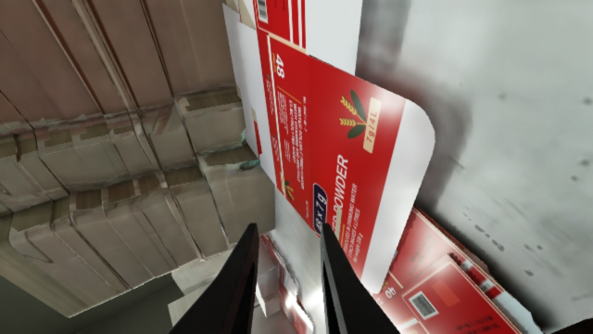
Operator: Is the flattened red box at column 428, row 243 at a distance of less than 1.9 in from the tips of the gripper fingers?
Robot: no
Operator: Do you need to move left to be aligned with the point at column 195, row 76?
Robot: yes
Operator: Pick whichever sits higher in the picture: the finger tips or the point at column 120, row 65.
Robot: the point at column 120, row 65
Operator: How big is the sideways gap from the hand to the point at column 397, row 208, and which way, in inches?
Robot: right: 3.0 in
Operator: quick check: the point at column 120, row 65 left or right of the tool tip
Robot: left
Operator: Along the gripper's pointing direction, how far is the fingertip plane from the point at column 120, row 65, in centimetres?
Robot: 29.1 cm
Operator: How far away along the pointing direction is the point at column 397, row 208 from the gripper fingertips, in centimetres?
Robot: 5.4 cm
